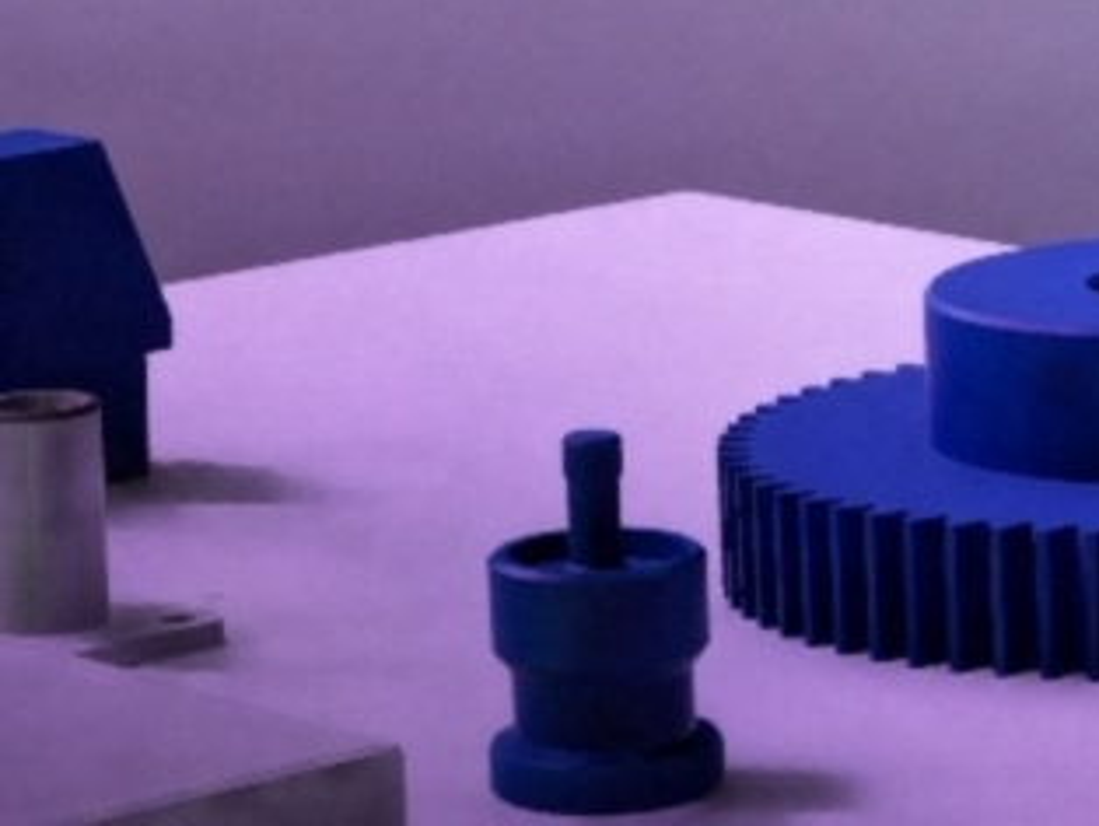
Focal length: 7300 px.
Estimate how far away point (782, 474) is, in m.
0.488
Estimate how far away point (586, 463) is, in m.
0.443
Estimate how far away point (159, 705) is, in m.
0.435
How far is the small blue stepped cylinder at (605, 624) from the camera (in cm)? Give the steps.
Real span ~ 2.3 cm
Endpoints: (605, 431), (605, 815)
Span in pixels = 815 - 431 = 384 px
Distance from the camera = focal length * real span / span in pixels = 7300 * 2.3 / 384 = 43.7 cm
